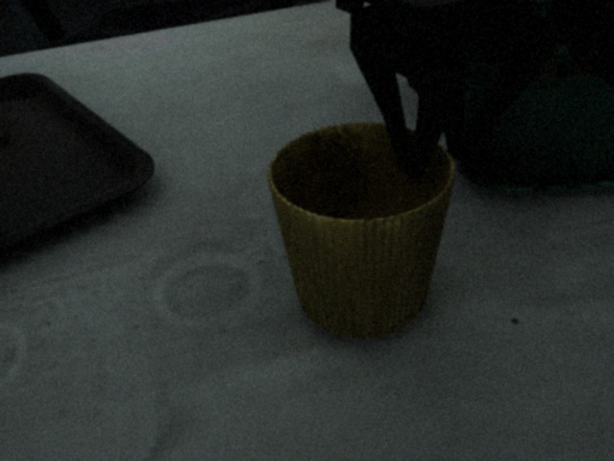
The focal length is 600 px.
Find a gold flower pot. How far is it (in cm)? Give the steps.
Position in the image: (351, 201)
Endpoints: (324, 330), (373, 122)
Size in the image = sqrt((373 - 324)^2 + (330 - 122)^2) = 214 px
Actual size ≈ 12.3 cm
Distance from the camera = focal length * actual size / size in the image = 600 * 12.3 / 214 = 34.5 cm
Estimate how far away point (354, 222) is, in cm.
27.7
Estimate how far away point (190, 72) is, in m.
0.666
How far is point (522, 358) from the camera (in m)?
0.326
